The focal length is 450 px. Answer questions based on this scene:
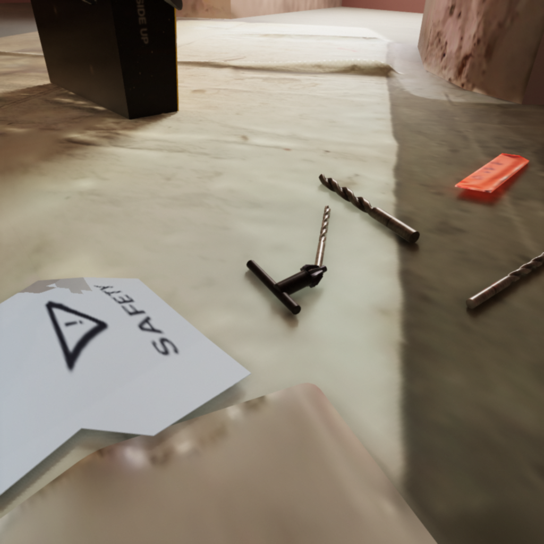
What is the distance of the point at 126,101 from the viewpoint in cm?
54.4

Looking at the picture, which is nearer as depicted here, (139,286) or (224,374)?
(224,374)

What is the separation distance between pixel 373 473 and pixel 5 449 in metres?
0.138

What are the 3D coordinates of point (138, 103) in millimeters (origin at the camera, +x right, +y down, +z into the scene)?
(-164, -207, 554)

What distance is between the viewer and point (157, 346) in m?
0.217

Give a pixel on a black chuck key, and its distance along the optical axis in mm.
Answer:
(295, 282), 253 mm

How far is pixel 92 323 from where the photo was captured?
231 millimetres

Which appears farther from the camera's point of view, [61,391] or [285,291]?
[285,291]

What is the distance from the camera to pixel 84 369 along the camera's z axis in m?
0.204

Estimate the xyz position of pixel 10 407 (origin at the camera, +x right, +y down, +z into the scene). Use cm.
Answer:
(-10.8, 5.6, 18.6)

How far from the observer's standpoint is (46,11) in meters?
0.637

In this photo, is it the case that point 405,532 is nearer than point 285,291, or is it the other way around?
point 405,532

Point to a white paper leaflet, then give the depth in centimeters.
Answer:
[162,376], 20.0 centimeters

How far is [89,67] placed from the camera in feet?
1.943

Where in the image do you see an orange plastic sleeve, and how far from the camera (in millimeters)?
(496,175), 404 millimeters

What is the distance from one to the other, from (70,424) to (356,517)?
0.114 meters

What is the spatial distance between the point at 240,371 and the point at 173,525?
0.069 metres

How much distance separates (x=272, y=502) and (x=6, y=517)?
88mm

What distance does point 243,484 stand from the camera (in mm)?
160

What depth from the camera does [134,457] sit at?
6.65 inches
